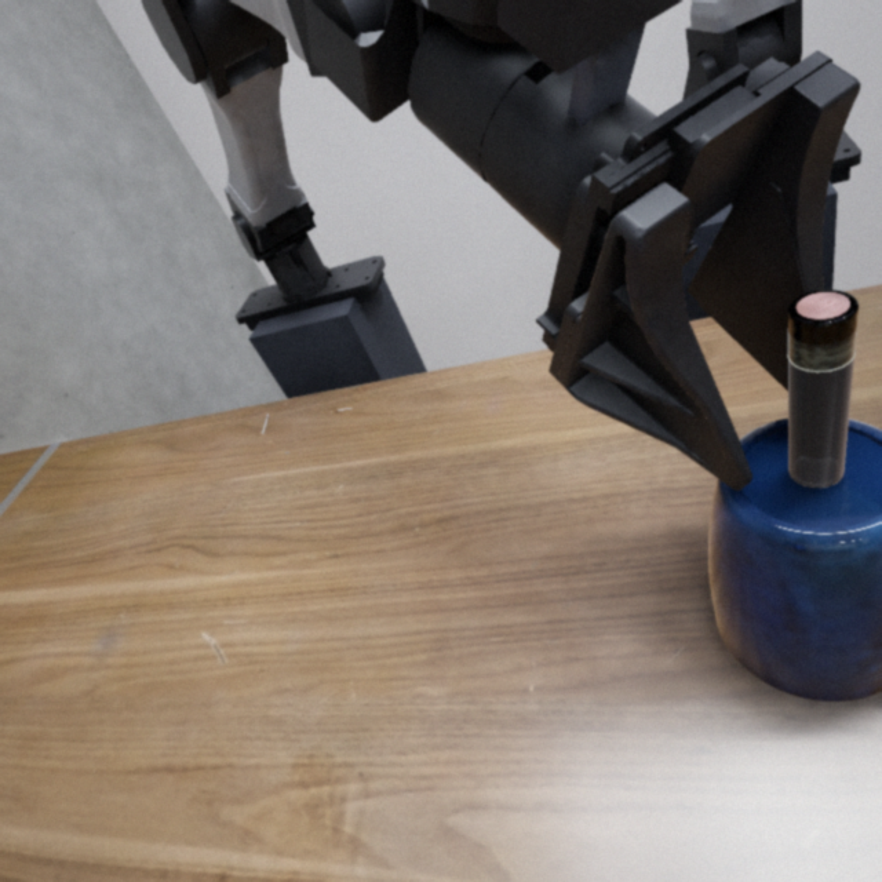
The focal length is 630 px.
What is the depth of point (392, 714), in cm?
34.7
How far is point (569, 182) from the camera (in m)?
0.221
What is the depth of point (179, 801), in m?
0.354
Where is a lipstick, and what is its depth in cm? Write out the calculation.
Position in the image: (809, 346)
Opposite edges: (823, 289), (823, 371)
Apparent size = 371 - 289 = 82 px
True size ~ 2.6 cm
Distance from the camera = focal length * true size / apparent size = 630 * 2.6 / 82 = 20.0 cm
